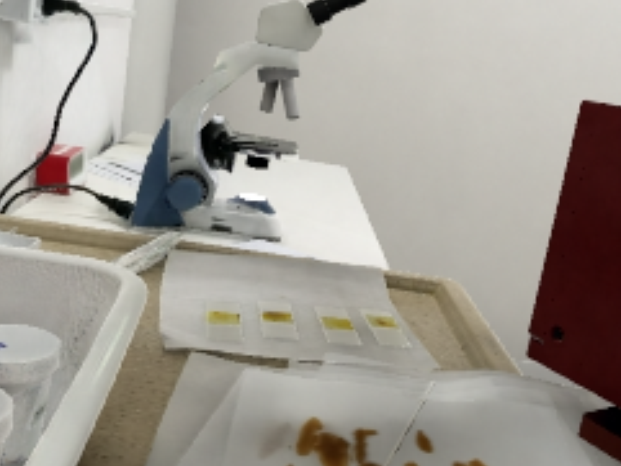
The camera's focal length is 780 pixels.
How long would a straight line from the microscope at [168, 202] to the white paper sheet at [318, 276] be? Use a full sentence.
The direct distance between the microscope at [168, 202] and the white paper sheet at [318, 276] works out to 467 mm.
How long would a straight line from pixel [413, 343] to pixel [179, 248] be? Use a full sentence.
The direct distance between pixel [413, 343] and pixel [179, 248] works out to 241 mm.
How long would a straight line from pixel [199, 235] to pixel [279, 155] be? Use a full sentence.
The direct distance between pixel [199, 235] and pixel [279, 155] works out to 160 mm.
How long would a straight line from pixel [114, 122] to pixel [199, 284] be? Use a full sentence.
The direct distance between pixel [114, 122] and pixel [199, 284] works out to 1204 mm.
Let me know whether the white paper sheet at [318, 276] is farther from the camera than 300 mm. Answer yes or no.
yes
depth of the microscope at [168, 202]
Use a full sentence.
The camera is separated from the microscope at [168, 202] by 1116 mm.
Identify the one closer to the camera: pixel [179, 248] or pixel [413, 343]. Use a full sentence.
Of the two, pixel [179, 248] and pixel [413, 343], the one nearest the camera is pixel [413, 343].
